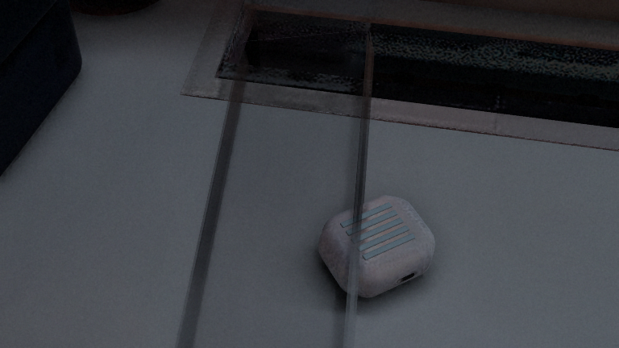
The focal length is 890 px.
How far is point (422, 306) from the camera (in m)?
0.397
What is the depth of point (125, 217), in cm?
43.2
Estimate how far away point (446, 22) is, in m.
0.515
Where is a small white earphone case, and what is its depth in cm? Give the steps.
Location: (387, 266)
Endpoints: (395, 286), (400, 198)
Size in pixels = √((400 − 395)² + (286 − 198)²) = 88 px
True size ≈ 4.1 cm
Depth = focal length × true size ÷ size in pixels = 890 × 4.1 ÷ 88 = 41.5 cm
